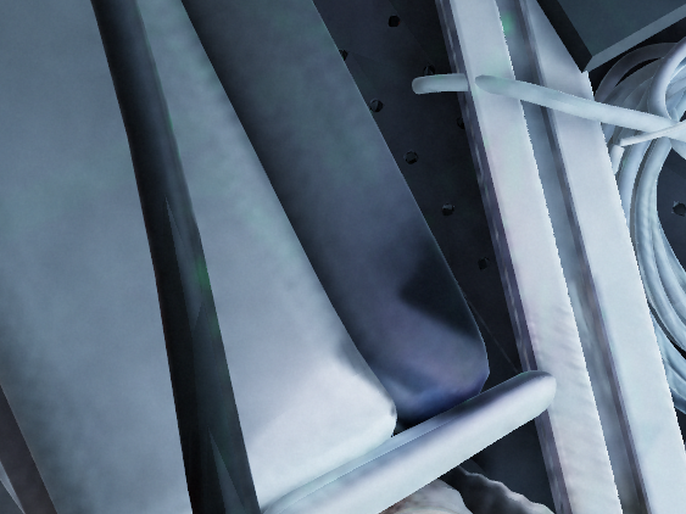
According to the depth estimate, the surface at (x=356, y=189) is 6 inches from the camera.
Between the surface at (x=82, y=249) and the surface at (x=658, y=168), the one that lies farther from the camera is the surface at (x=658, y=168).
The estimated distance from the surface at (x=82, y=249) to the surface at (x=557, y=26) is 6 inches.
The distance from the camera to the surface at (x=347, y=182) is 6 inches.
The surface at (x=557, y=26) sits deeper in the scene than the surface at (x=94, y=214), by 1 inch.
